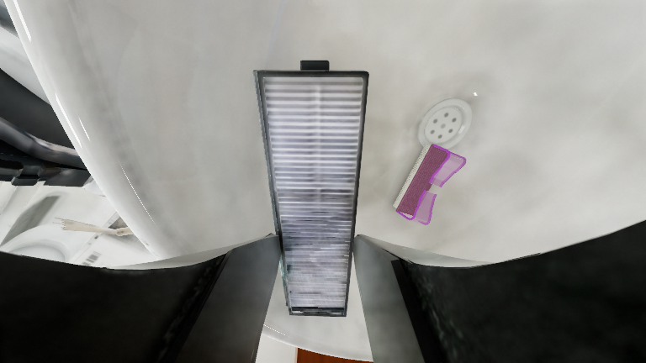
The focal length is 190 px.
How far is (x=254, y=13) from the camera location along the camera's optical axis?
0.298 ft

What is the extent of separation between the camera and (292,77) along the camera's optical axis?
0.069 metres

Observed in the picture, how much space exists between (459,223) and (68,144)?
0.343 meters

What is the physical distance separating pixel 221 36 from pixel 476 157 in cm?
24.5

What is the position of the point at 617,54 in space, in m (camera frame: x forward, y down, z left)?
(0.142, -0.096, -0.222)

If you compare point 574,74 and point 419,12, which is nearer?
point 419,12

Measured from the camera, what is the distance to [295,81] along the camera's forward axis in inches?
2.77

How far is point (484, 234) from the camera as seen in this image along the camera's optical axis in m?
0.227

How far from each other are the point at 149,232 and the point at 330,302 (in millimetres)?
108

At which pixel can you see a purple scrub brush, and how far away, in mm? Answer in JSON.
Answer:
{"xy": [420, 213], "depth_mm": 184}

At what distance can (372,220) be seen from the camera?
0.219 m

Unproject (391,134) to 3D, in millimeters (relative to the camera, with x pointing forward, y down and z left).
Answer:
(185, -46, -67)

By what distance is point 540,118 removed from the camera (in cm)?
17.7

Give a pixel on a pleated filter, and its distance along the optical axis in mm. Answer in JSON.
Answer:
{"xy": [322, 207], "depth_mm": 94}

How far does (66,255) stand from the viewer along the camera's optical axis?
0.229m

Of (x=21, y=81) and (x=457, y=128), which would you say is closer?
(x=21, y=81)

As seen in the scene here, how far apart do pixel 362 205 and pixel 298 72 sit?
16.5 centimetres

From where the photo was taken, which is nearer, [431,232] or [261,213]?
[261,213]

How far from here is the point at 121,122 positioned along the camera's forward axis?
0.063 metres
